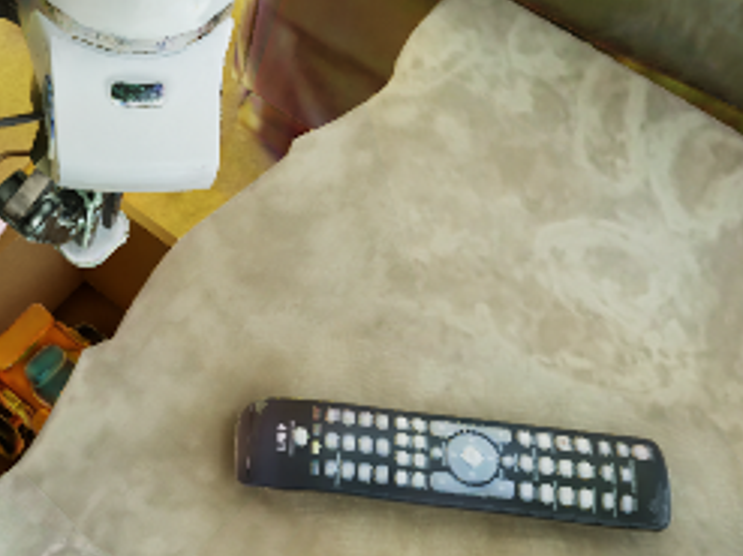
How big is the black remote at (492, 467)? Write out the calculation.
Real span ≈ 21.3 cm
Endpoints: (235, 438), (670, 488)
Span in pixels = sqrt((670 - 235)^2 + (488 - 438)^2) = 438 px
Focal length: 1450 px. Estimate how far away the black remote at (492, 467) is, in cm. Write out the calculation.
Depth = focal length * real span / span in pixels = 1450 * 21.3 / 438 = 70.5 cm
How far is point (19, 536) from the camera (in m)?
0.70
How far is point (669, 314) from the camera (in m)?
0.78
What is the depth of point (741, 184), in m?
0.83
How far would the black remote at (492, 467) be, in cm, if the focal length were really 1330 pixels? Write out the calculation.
Depth = focal length * real span / span in pixels = 1330 * 21.3 / 438 = 64.7 cm
